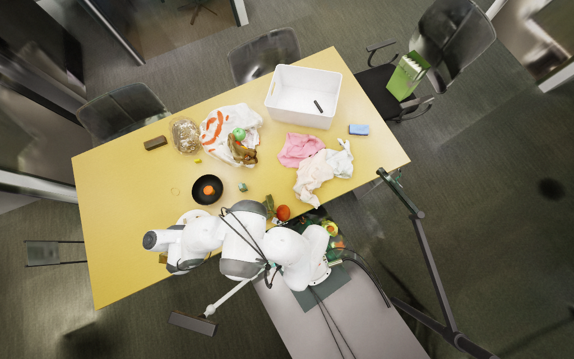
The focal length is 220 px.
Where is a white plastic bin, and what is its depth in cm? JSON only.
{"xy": [300, 107], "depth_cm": 135.0}
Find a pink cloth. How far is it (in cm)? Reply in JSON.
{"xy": [289, 159], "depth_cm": 125.8}
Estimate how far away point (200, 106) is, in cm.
140.6
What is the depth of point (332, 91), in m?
1.34
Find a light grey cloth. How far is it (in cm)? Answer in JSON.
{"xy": [338, 160], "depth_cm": 119.1}
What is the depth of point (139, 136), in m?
1.38
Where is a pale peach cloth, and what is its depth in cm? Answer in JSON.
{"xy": [322, 171], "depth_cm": 116.4}
